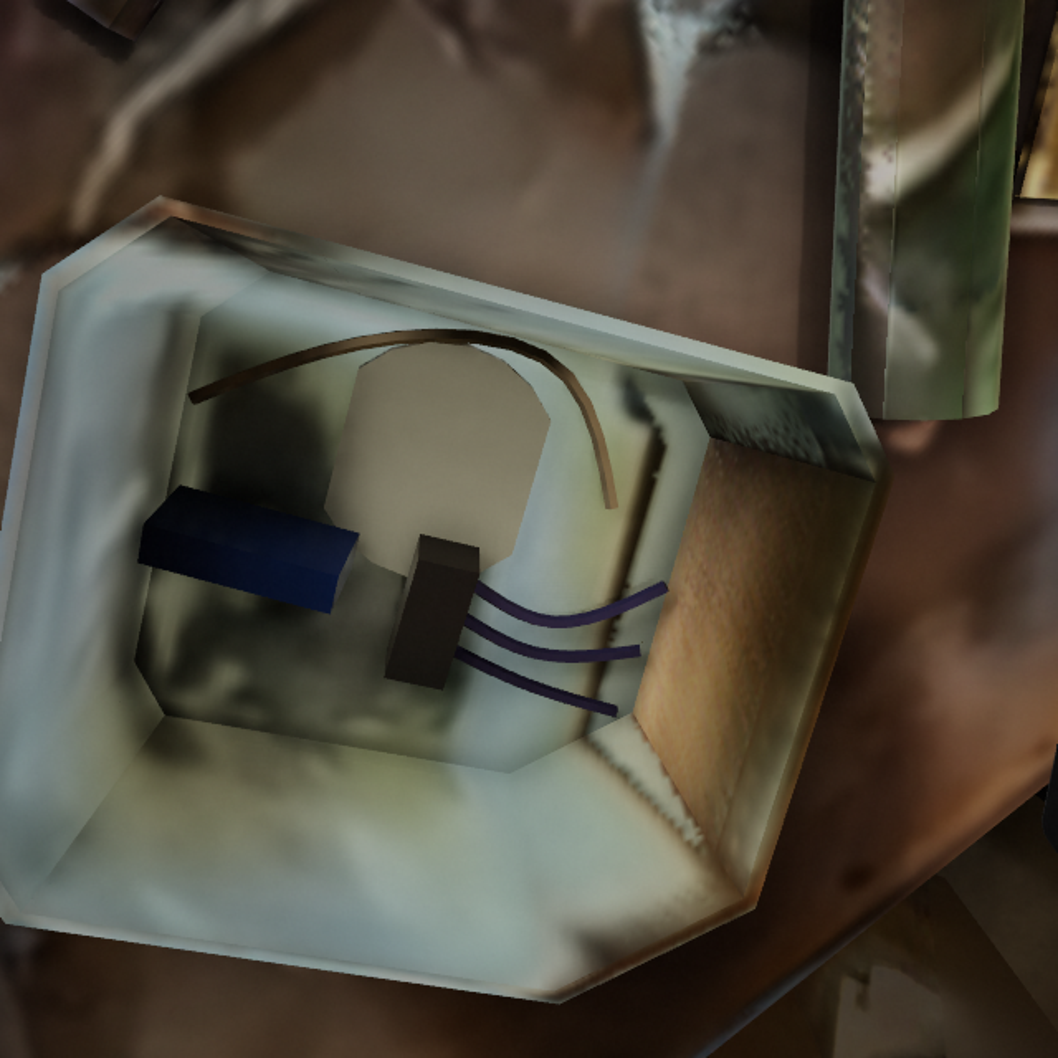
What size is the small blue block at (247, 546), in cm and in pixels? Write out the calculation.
Actual span ~ 1.9 cm
Endpoints: (147, 520), (348, 574)
Apparent span = sqrt((348 - 147)**2 + (574 - 520)**2) = 208 px
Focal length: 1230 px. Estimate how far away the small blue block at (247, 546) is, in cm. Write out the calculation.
Depth = focal length * actual span / apparent span = 1230 * 1.9 / 208 = 11.2 cm
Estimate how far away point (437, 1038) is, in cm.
14.4
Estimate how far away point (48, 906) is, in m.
0.100
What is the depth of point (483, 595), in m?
0.120
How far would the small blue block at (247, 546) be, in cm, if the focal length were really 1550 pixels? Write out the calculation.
Depth = focal length * actual span / apparent span = 1550 * 1.9 / 208 = 14.2 cm
